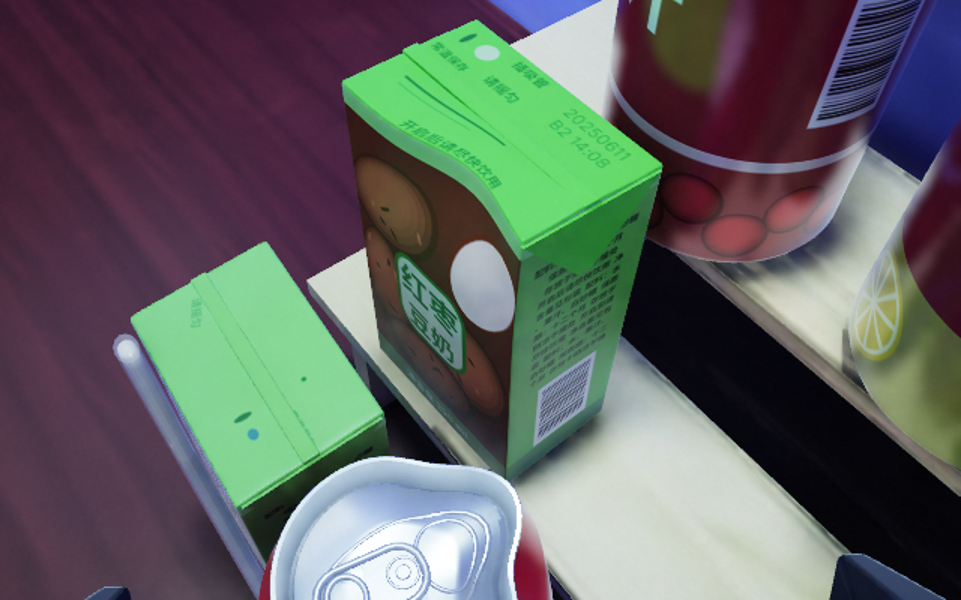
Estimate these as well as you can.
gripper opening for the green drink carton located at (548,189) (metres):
0.10
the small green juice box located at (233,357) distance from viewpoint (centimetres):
22
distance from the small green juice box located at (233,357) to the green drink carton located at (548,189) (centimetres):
10
